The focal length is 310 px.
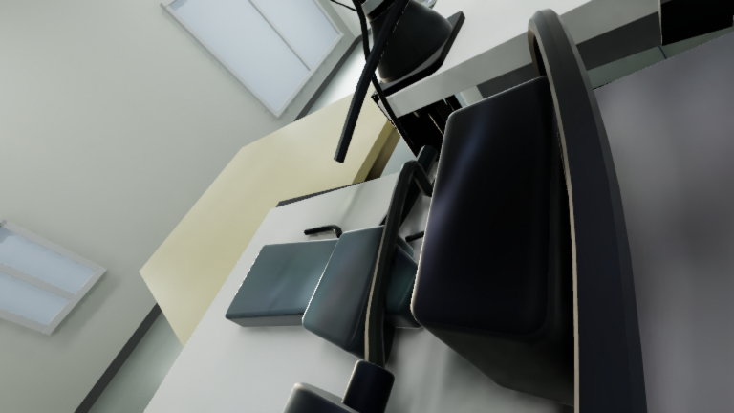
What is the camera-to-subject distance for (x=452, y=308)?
0.229ft

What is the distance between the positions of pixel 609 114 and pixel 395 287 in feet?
0.311

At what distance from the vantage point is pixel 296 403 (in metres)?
0.094

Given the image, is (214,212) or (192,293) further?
(214,212)

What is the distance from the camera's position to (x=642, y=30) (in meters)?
0.199

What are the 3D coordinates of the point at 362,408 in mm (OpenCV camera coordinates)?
(-1, 61, 95)

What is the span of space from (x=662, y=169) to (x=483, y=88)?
0.225 m

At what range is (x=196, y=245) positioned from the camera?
59.2 centimetres

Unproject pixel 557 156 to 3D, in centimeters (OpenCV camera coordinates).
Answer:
(5.1, -1.3, 8.4)

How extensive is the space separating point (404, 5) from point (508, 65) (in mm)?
94

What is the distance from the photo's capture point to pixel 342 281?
0.151 meters

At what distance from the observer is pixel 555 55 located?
7.3 cm

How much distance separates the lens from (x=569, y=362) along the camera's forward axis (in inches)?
2.59

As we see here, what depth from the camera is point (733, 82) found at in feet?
0.206

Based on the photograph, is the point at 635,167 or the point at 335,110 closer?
the point at 635,167

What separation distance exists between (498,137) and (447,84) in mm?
134

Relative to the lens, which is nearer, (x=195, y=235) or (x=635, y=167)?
(x=635, y=167)
